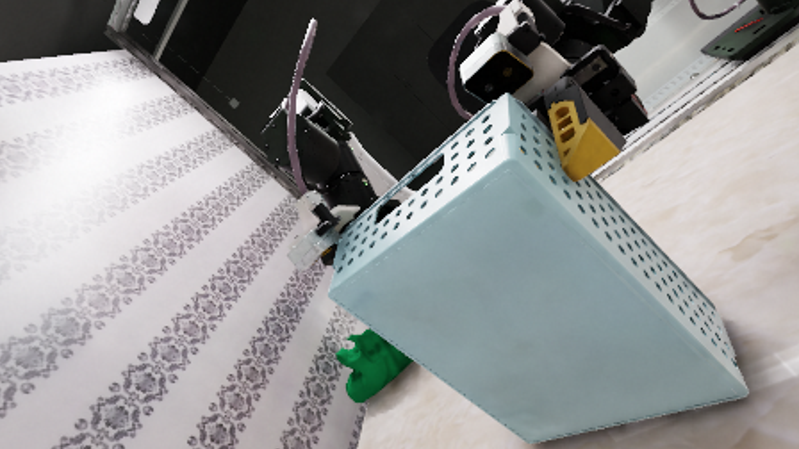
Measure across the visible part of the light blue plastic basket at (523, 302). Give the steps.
True size ≈ 21.2 cm
Opposite edges: (459, 393), (638, 224)
Apparent size = √((638 - 459)² + (393 - 224)²) = 246 px
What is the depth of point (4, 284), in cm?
55.2
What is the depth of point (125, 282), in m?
0.670
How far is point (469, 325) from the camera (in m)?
0.326
